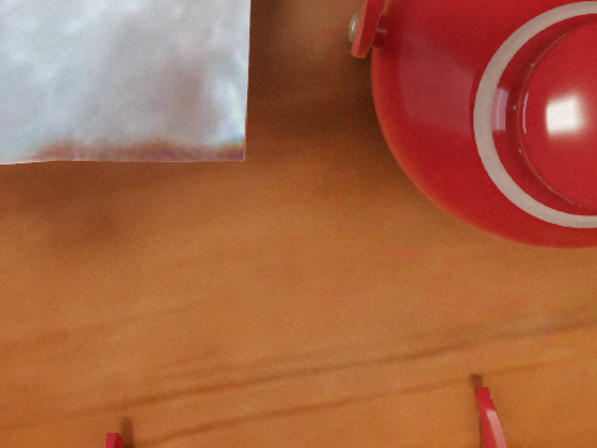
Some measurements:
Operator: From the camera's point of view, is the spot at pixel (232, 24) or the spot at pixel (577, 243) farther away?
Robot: spot at pixel (577, 243)
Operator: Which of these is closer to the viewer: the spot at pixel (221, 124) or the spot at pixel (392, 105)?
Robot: spot at pixel (221, 124)
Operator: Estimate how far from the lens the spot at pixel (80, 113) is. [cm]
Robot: 18.5
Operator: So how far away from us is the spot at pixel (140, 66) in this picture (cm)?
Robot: 18.4
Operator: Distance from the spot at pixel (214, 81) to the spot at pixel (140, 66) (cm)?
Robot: 1.8
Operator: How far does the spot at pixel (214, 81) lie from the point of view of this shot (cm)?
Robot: 18.6
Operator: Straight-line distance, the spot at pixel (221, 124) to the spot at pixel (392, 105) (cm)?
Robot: 10.1
